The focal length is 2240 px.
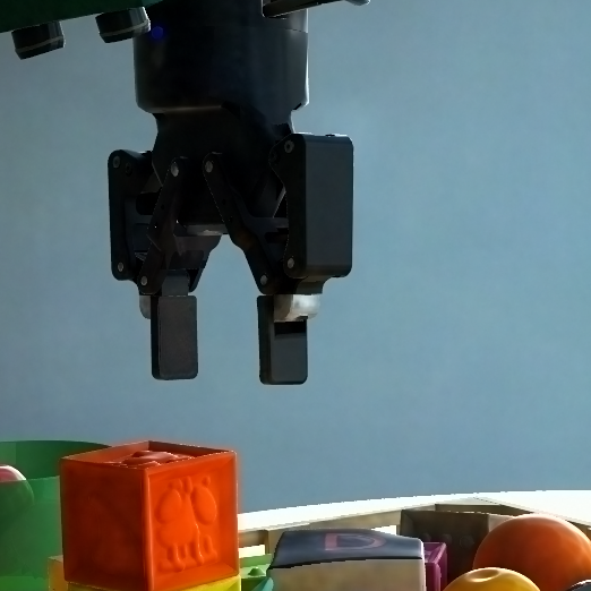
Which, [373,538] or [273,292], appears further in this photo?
[373,538]

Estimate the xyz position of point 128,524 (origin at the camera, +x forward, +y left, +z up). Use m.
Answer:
(0.923, 0.069, -0.095)

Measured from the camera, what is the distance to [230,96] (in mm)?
943

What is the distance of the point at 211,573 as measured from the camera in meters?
0.941

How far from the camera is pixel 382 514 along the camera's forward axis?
4.484ft

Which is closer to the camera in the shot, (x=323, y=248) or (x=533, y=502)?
(x=323, y=248)

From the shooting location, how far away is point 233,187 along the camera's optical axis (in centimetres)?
95.2

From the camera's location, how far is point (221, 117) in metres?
0.961

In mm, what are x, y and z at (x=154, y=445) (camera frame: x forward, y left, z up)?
(976, 62, -65)

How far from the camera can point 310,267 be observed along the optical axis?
921mm

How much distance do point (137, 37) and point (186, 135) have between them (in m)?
0.049

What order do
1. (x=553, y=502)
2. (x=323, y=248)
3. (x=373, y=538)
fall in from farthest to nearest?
(x=553, y=502) → (x=373, y=538) → (x=323, y=248)

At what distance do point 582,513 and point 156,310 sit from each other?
2.272ft

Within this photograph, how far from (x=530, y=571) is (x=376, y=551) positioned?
141mm

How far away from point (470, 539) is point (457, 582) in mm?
112

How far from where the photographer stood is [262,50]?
37.31 inches

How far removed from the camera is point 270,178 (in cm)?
95.9

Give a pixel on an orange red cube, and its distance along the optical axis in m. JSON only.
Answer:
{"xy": [119, 500], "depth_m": 0.926}
